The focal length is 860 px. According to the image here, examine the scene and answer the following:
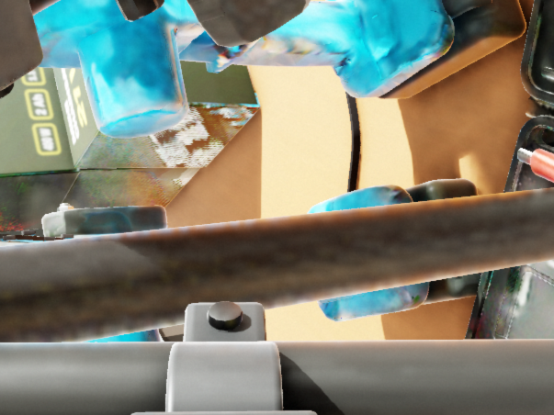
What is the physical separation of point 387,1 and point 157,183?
387mm

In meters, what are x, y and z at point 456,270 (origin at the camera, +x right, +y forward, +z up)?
(0.048, 0.237, -0.017)

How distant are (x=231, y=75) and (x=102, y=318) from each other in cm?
57.0

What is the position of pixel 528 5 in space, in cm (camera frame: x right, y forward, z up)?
(14.3, 49.5, 11.5)

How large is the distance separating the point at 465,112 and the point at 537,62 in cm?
7.6

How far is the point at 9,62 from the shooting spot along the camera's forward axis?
18.5 cm

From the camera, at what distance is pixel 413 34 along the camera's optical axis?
49.2 centimetres

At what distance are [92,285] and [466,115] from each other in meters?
0.406

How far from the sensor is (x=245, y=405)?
0.103 meters

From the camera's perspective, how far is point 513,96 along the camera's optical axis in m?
0.509

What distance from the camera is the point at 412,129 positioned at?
0.582m

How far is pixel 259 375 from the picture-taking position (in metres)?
0.106

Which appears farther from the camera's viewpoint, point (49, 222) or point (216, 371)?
point (49, 222)

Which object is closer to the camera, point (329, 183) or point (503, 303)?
point (503, 303)

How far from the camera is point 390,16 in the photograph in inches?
19.79

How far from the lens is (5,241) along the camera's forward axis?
1.250 ft

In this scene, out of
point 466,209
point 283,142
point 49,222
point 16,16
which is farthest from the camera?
point 283,142

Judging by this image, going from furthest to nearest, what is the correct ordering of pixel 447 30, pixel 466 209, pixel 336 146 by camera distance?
pixel 336 146 > pixel 447 30 > pixel 466 209

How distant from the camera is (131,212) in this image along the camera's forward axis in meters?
0.437

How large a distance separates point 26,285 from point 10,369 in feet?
0.177

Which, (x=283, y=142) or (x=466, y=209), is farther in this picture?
(x=283, y=142)

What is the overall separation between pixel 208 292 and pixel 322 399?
7.8cm

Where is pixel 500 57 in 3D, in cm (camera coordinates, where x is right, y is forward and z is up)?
(13.2, 51.5, 8.9)
